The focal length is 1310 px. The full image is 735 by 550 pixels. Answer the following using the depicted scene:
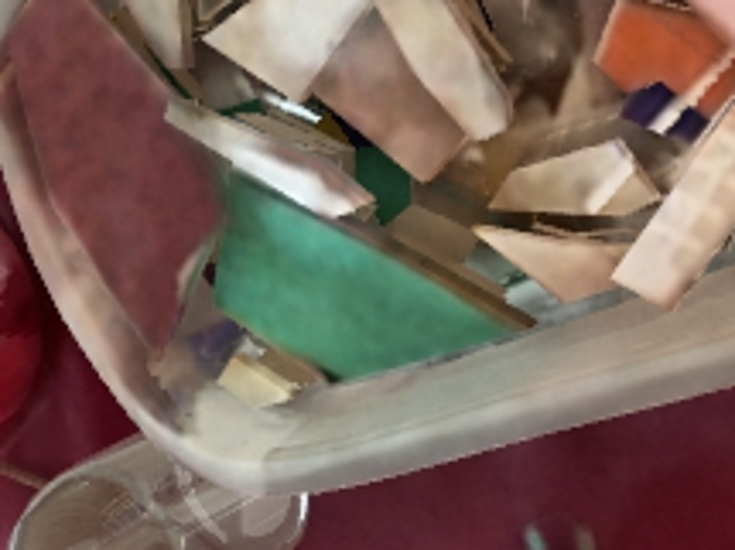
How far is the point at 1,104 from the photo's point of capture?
14.26 inches

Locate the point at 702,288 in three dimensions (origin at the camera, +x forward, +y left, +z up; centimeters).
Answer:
(31.8, -7.8, -0.3)

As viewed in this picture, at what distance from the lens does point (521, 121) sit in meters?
0.33

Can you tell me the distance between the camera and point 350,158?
0.36 m

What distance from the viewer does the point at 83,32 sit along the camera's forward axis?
35.7 cm

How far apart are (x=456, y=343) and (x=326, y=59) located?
0.261 feet

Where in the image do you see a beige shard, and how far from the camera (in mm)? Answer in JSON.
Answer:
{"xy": [418, 22], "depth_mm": 315}

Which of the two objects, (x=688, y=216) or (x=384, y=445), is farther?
(x=384, y=445)

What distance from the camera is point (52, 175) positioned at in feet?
1.20

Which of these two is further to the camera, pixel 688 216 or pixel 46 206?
pixel 46 206

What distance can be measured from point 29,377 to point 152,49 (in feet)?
0.46

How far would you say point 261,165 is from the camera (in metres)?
0.34

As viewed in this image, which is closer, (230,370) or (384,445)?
(384,445)

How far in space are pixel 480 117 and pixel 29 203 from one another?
13.4cm

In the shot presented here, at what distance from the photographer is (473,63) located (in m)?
0.31

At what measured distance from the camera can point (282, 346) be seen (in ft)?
1.19

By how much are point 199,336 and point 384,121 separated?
0.299ft

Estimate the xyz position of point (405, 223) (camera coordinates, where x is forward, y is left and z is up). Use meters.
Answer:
(0.356, -0.010, 0.014)
